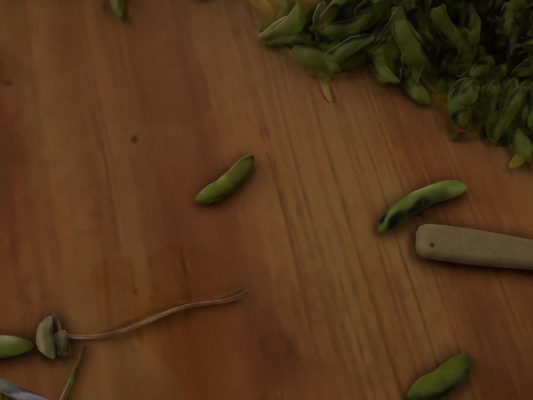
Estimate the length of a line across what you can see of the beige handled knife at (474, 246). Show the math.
True span ≈ 2.2 cm
Endpoints: (472, 264), (477, 229)
Span in pixels = √((477 - 472)² + (264 - 229)²) = 35 px
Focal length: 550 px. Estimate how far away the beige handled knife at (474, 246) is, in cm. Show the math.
Depth = focal length · true span / span in pixels = 550 · 2.2 / 35 = 34.6 cm
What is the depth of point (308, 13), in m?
0.396
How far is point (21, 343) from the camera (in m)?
0.322
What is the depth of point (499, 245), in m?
0.343
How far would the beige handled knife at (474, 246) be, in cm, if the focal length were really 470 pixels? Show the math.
Depth = focal length · true span / span in pixels = 470 · 2.2 / 35 = 29.5 cm
